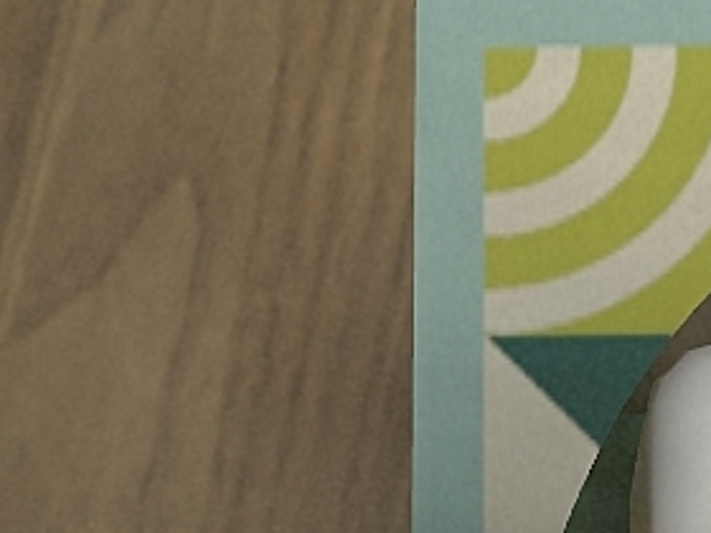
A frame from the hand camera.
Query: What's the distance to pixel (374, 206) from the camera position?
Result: approximately 14.8 in
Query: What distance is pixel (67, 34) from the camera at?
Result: approximately 15.3 in
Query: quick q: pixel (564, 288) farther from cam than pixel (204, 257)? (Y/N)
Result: N
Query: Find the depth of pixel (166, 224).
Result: approximately 14.9 in
